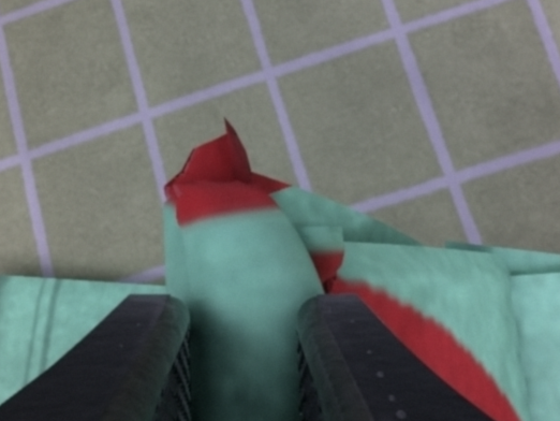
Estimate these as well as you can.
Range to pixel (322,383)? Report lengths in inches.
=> ~3.0in
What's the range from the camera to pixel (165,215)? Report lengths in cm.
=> ~11.2cm
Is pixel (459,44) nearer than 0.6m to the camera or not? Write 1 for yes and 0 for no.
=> 1
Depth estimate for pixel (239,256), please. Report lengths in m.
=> ~0.098m
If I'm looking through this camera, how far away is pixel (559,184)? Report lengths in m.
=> ~0.269m
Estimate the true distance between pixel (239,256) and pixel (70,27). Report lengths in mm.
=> ~224mm
